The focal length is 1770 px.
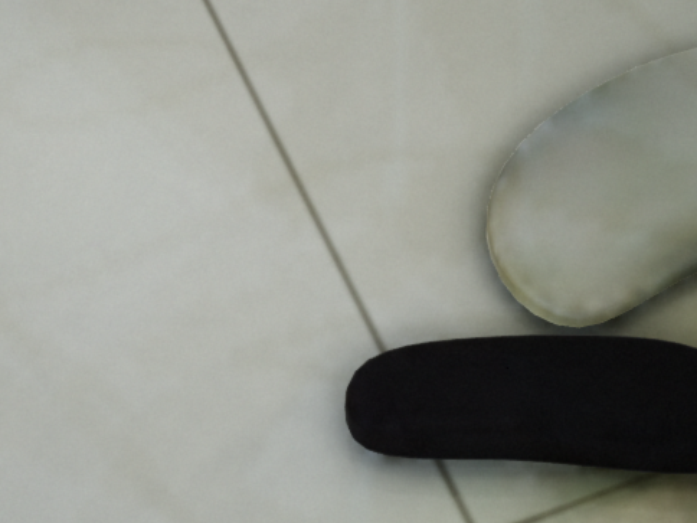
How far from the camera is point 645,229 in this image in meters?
0.544

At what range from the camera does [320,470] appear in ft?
1.666

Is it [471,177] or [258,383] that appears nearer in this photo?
[258,383]

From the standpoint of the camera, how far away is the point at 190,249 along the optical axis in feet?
1.840

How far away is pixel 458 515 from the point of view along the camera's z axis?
49.6 cm

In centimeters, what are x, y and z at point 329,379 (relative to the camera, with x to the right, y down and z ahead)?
(-0.6, 3.5, 52.7)

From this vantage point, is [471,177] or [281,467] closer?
[281,467]

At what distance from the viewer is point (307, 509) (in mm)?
500

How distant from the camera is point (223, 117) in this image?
59.6 cm

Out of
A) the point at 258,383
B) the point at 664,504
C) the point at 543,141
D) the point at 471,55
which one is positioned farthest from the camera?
the point at 471,55

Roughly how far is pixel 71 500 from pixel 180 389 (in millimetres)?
47

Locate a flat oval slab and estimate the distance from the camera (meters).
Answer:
(647,144), 0.565 meters

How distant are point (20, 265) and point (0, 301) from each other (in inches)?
0.59

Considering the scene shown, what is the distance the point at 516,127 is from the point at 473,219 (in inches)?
1.66

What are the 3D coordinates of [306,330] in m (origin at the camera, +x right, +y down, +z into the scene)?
(-0.013, 0.021, 0.539)

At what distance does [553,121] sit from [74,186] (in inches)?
6.24

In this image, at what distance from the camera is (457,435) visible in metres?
0.493

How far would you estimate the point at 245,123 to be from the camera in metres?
0.594
